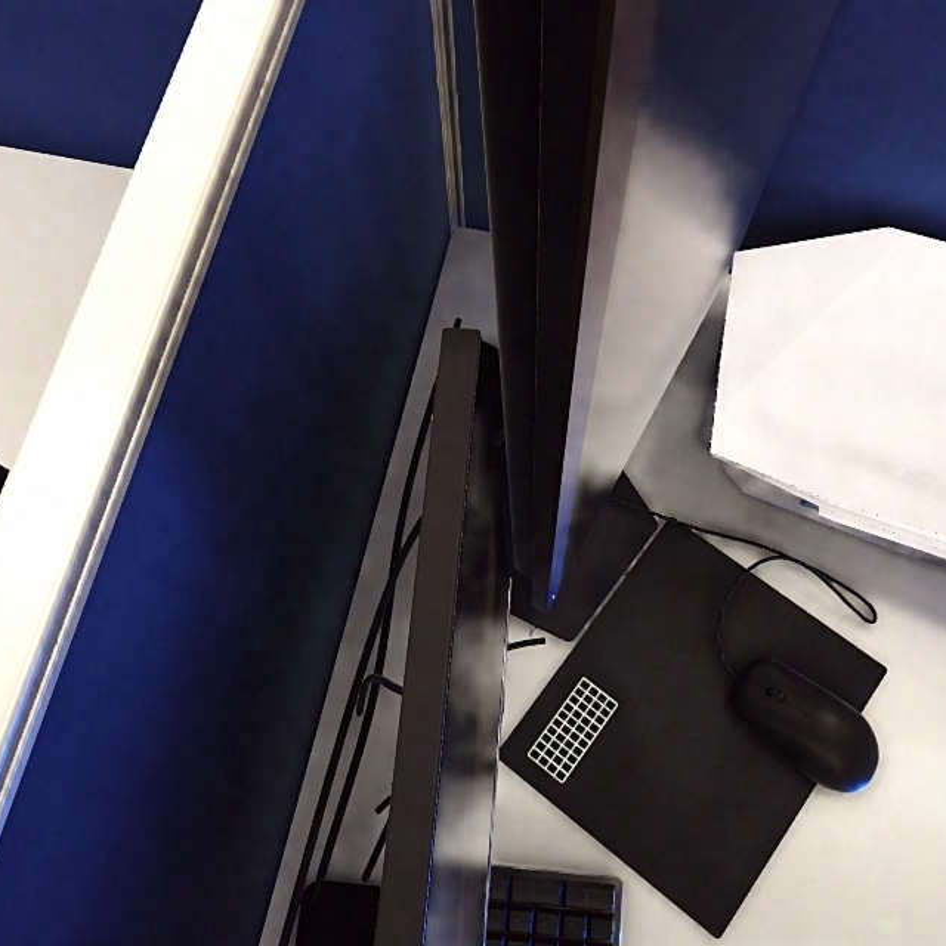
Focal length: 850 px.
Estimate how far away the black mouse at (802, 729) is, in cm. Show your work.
Physical size ~ 6.0 cm
Endpoints: (782, 755), (832, 693)
Apparent size = sqrt((832 - 782)**2 + (755 - 693)**2) = 80 px
Distance from the camera = focal length * physical size / apparent size = 850 * 6.0 / 80 = 63.8 cm
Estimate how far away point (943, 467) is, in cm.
62.0
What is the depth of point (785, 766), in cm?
65.9
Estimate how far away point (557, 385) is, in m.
0.275
